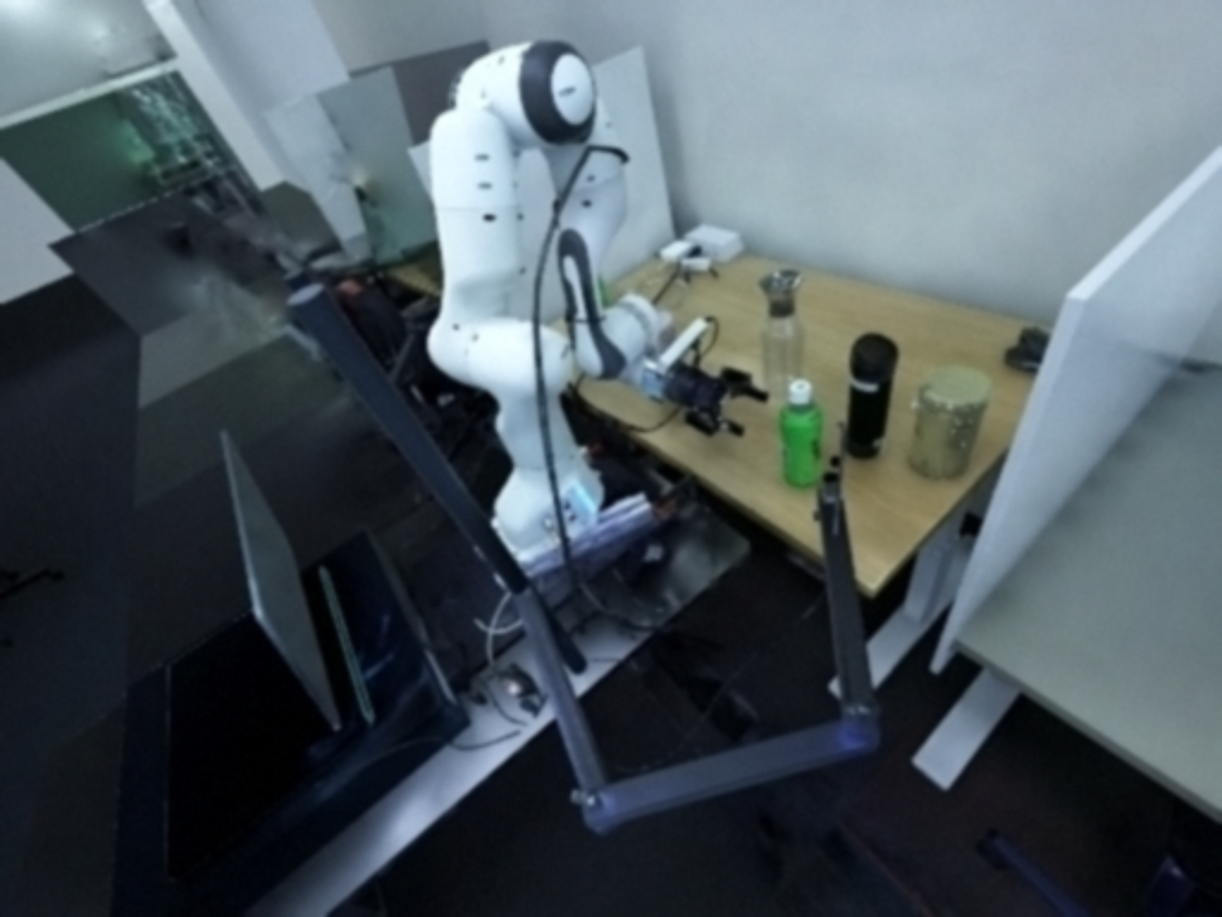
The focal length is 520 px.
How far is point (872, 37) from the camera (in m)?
1.086
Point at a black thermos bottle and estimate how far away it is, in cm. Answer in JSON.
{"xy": [874, 409], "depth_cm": 85.2}
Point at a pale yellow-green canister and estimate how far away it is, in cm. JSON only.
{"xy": [951, 445], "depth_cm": 81.2}
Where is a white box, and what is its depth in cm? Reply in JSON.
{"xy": [724, 249], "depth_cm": 155.4}
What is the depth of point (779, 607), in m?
1.571
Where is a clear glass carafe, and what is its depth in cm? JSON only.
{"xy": [781, 347], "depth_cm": 100.1}
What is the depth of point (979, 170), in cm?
107.7
